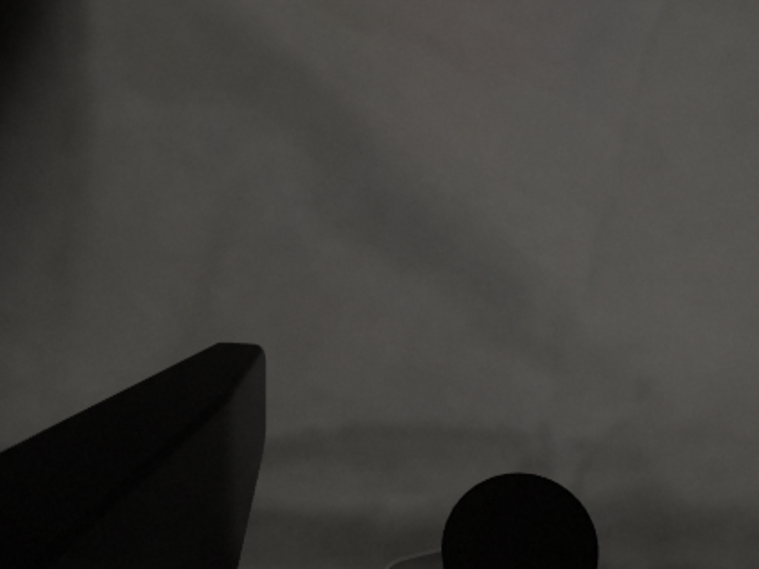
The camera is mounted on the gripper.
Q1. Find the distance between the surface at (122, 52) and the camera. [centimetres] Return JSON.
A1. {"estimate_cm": 26.0}

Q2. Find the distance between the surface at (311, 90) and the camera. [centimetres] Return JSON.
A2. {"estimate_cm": 25.4}

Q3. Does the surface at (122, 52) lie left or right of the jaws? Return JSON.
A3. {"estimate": "left"}

